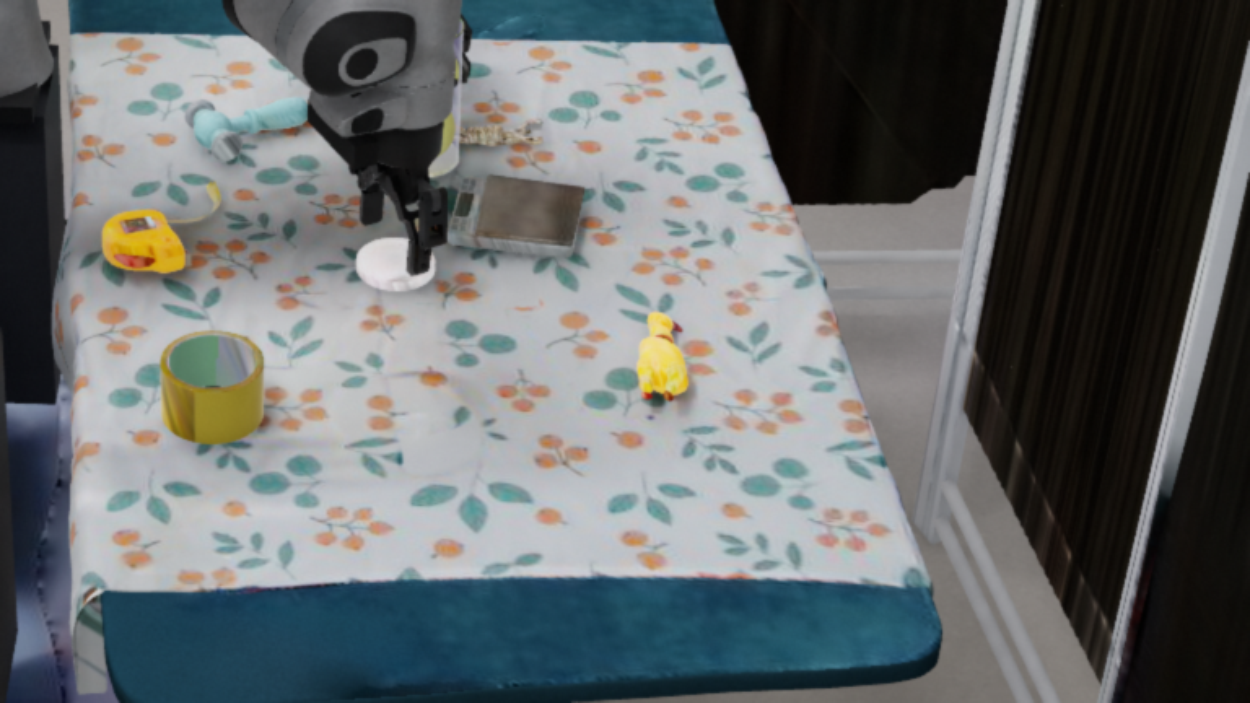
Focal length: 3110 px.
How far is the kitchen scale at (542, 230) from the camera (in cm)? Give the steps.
Actual span ≈ 12.4 cm
Edge pixels: (454, 207), (577, 223)
Span in pixels = √((577 − 454)² + (223 − 207)²) = 124 px
Distance = focal length × actual span ÷ span in pixels = 3110 × 12.4 ÷ 124 = 311.0 cm
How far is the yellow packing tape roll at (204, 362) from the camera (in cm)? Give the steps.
Actual span ≈ 10.8 cm
Edge pixels: (211, 330), (211, 444)
Span in pixels = 444 − 330 = 114 px
Distance = focal length × actual span ÷ span in pixels = 3110 × 10.8 ÷ 114 = 294.6 cm
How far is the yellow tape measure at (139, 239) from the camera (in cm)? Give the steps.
Actual span ≈ 7.7 cm
Edge pixels: (102, 236), (182, 243)
Span in pixels = √((182 − 102)² + (243 − 236)²) = 80 px
Distance = focal length × actual span ÷ span in pixels = 3110 × 7.7 ÷ 80 = 299.3 cm
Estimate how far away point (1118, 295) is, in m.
3.227
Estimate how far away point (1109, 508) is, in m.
3.297
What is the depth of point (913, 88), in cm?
402.0
